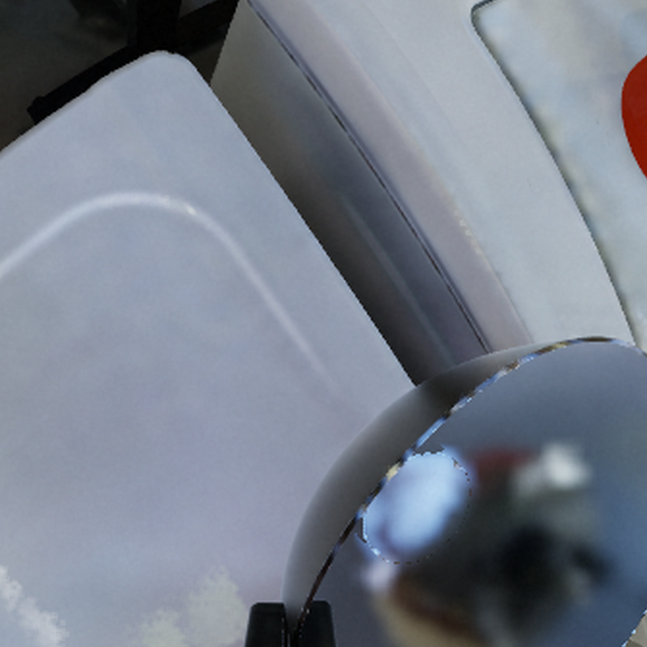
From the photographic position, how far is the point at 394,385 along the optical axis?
0.212m

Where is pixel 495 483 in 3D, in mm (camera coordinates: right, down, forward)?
(57, 53, 149)

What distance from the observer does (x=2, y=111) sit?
87.7 cm

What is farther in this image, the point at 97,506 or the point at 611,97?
the point at 611,97

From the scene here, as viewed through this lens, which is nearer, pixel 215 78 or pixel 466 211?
pixel 466 211

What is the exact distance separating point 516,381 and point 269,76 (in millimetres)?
226

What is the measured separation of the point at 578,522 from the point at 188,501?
148 millimetres

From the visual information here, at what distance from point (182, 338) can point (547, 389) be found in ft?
0.428

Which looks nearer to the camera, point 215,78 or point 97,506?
point 97,506

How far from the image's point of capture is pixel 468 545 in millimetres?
149

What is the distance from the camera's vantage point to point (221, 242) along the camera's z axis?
0.182m

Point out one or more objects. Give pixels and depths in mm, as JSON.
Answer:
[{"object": "silver bowl", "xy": [495, 630], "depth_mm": 133}]

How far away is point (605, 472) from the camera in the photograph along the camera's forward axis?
0.431ft

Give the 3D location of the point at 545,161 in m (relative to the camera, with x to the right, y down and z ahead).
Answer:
(0.125, -0.089, 0.242)

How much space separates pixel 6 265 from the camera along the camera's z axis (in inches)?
6.11

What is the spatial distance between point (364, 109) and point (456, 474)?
6.61 inches

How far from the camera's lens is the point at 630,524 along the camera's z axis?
0.124 meters

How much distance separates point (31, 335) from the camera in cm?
16.2
